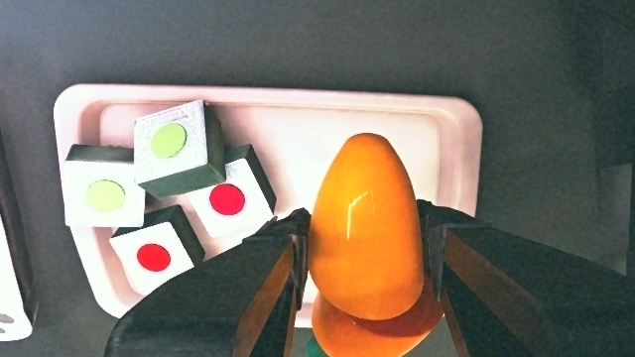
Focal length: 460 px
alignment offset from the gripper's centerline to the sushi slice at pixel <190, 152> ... left by 7.3 centimetres and down by 1.3 centimetres
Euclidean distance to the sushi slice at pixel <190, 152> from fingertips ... 10.1 centimetres
